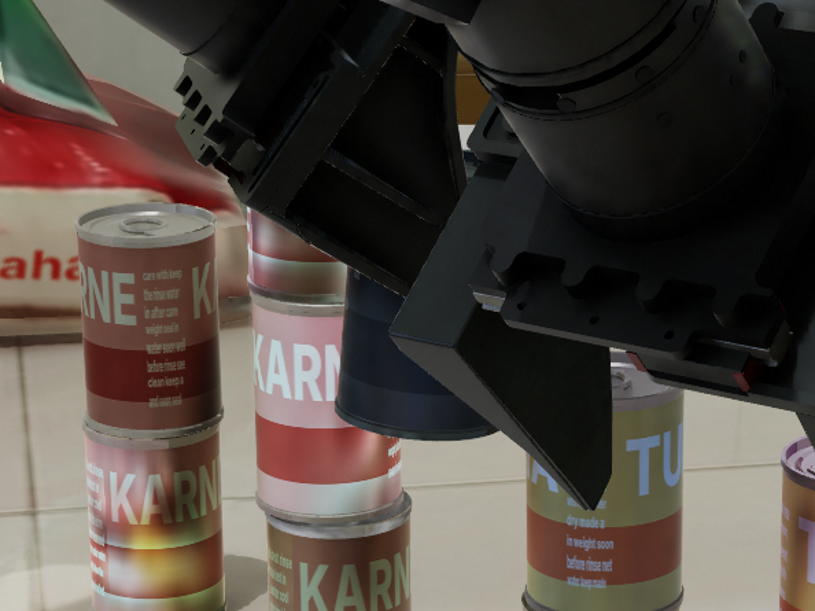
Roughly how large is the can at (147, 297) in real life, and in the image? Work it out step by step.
True size: about 9.6 cm
Endpoints: (144, 201), (153, 437)
Apparent size = sqrt((153 - 144)^2 + (437 - 201)^2) = 236 px
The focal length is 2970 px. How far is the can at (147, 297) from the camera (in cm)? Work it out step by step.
Distance = focal length * true size / apparent size = 2970 * 9.6 / 236 = 120.8 cm
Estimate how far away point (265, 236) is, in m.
1.033
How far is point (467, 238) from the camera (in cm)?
71.6
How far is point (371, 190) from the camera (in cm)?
85.7
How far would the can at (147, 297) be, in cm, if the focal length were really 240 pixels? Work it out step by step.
Distance = focal length * true size / apparent size = 240 * 9.6 / 236 = 9.8 cm
